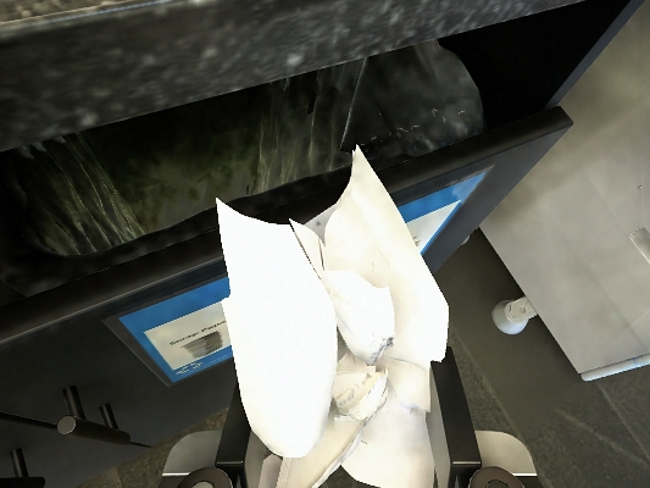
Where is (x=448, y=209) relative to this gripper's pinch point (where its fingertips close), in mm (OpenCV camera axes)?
(100, -66, 257)

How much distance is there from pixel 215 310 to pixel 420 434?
8.81 inches

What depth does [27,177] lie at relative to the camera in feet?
1.139

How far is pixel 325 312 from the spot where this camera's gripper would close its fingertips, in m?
0.044

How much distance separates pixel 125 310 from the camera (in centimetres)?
27.0

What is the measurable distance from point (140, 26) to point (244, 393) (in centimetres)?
8.7

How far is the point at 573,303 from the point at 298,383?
36.91 inches

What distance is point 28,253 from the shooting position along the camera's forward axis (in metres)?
0.297

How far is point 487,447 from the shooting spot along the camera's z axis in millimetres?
107

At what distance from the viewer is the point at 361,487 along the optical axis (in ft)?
2.774

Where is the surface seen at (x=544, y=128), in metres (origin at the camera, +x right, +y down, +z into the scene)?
(0.170, -0.089, 0.353)

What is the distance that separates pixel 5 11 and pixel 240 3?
49 mm

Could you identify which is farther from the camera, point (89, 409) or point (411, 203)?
point (89, 409)

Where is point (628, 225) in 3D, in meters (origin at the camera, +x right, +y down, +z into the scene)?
(0.484, -0.030, 0.720)

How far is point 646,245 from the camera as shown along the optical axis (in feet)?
2.359

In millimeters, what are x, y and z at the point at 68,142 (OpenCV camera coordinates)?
(-291, -116, 540)

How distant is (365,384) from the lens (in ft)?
0.383

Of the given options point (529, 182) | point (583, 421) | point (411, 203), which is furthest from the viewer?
point (583, 421)

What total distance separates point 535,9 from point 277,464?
18.5 centimetres

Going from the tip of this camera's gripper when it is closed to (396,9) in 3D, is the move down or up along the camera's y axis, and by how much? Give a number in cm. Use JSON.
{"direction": "up", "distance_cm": 10.8}

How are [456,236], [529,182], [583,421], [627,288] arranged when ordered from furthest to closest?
[583,421], [529,182], [627,288], [456,236]

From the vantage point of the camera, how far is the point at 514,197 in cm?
93.5

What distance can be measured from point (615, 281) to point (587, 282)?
6.1cm

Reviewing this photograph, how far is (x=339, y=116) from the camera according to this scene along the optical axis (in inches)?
20.02

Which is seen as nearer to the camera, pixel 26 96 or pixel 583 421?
pixel 26 96

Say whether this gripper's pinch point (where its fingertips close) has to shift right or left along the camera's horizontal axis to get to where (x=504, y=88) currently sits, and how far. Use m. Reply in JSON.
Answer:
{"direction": "right", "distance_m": 0.147}

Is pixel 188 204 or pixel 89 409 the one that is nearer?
pixel 89 409
